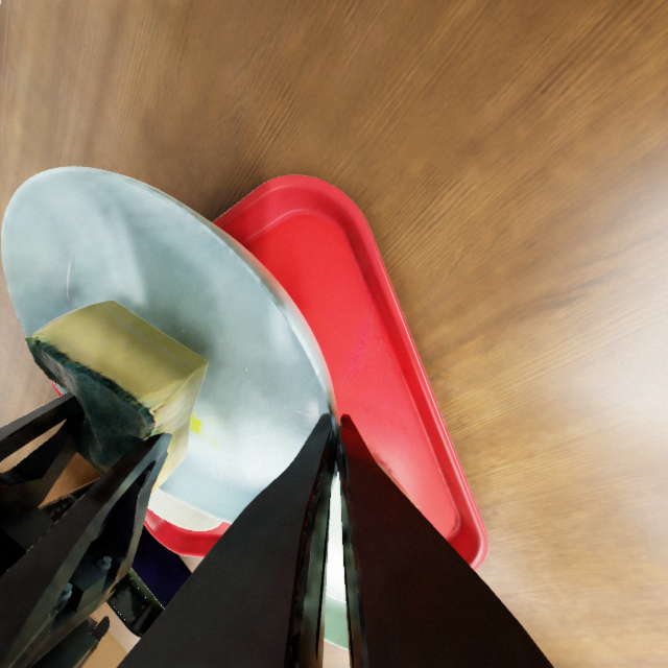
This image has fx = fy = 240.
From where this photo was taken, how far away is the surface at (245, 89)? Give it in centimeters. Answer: It's roughly 14.1 cm from the lens.
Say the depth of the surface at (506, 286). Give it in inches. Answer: 5.0 in or so.
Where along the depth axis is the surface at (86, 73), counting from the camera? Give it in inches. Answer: Its depth is about 6.7 in.
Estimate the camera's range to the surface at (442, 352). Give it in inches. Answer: I'd estimate 5.8 in.
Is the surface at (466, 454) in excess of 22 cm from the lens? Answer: No.
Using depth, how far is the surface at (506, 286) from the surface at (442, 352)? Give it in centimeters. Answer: They're about 4.9 cm apart.
